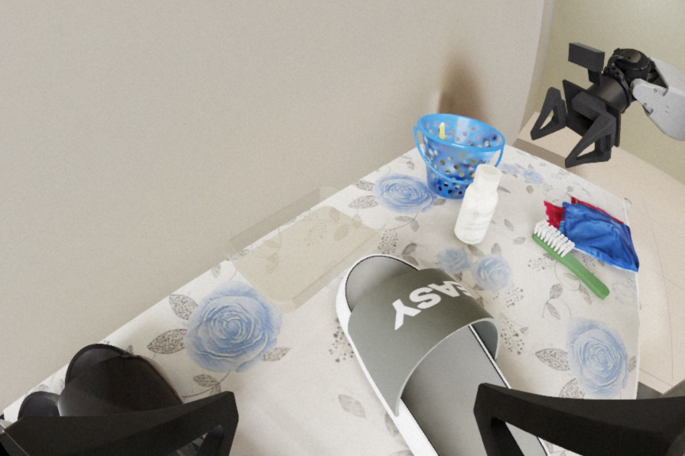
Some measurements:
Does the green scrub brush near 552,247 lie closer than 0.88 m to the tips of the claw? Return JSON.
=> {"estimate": true}
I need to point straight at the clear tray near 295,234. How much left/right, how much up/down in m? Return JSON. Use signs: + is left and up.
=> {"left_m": 0.07, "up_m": 0.04}
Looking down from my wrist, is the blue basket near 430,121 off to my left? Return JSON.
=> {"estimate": false}
